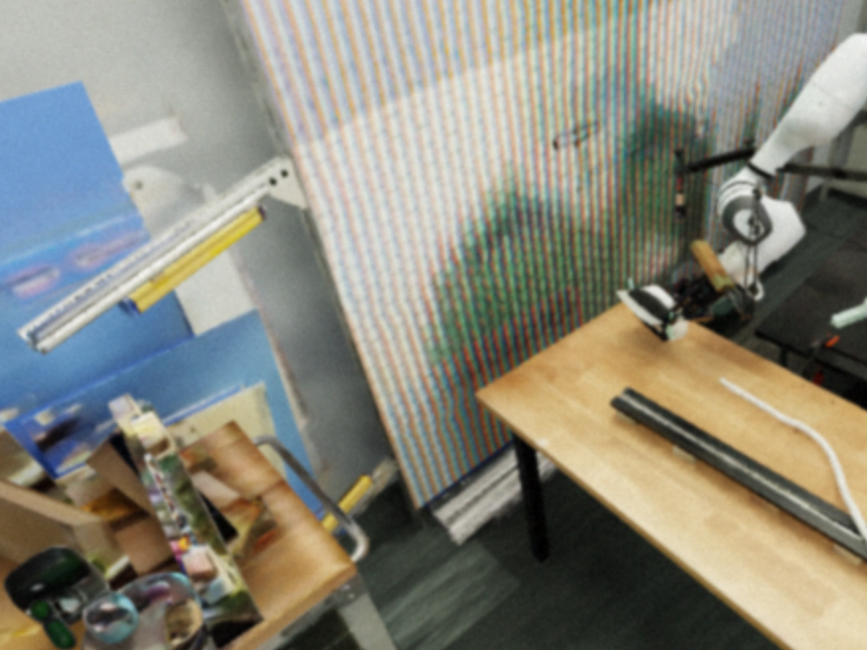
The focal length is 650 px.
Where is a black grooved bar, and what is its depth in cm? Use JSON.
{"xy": [856, 552], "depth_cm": 117.7}
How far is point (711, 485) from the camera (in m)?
1.39
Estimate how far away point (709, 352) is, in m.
1.69
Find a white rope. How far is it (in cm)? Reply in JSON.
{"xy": [781, 417], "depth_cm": 148.4}
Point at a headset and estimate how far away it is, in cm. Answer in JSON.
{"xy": [646, 303], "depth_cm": 162.8}
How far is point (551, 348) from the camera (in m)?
1.78
